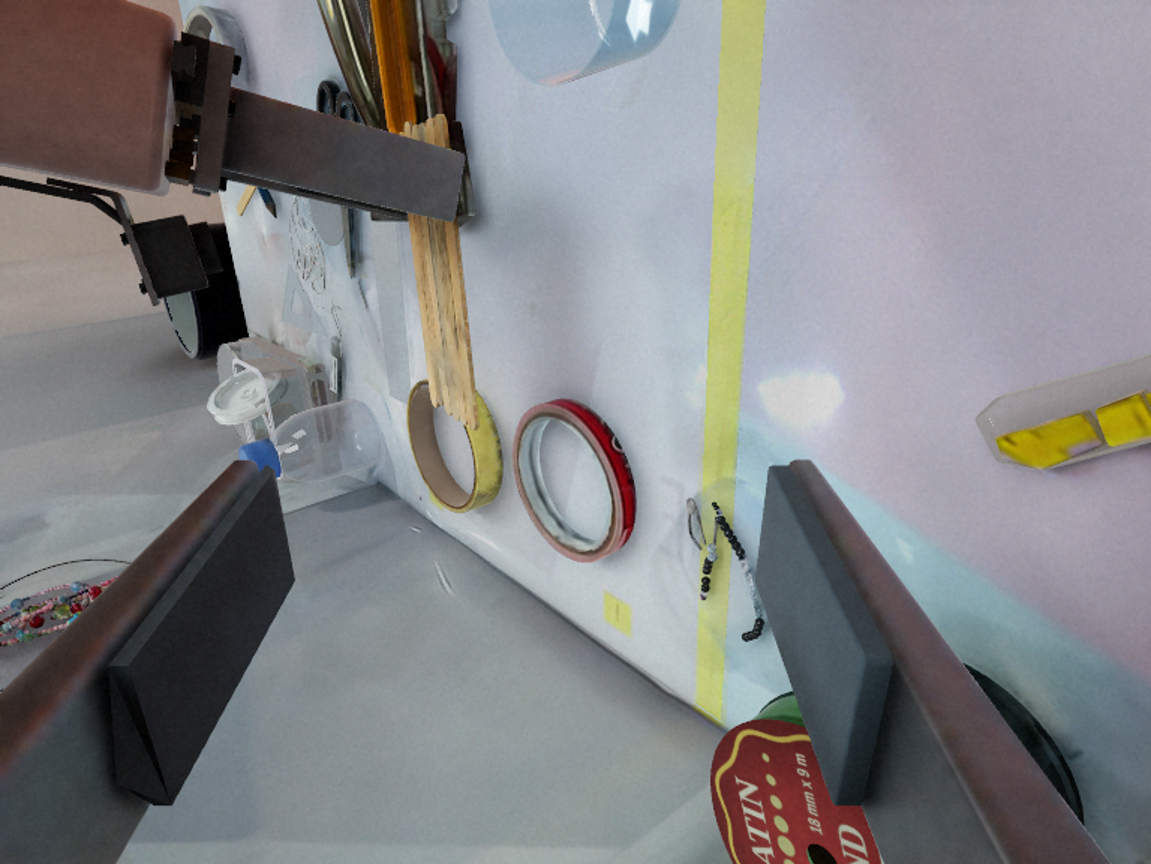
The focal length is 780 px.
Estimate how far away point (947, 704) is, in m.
0.07
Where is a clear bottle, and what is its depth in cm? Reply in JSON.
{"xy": [325, 444], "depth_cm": 56.1}
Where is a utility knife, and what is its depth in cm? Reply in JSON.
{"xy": [1058, 419], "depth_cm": 20.7}
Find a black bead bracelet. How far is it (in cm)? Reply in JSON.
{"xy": [748, 638], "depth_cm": 32.8}
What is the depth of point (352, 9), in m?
0.43
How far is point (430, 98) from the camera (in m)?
0.40
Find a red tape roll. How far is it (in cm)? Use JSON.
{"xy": [561, 531], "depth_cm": 41.4}
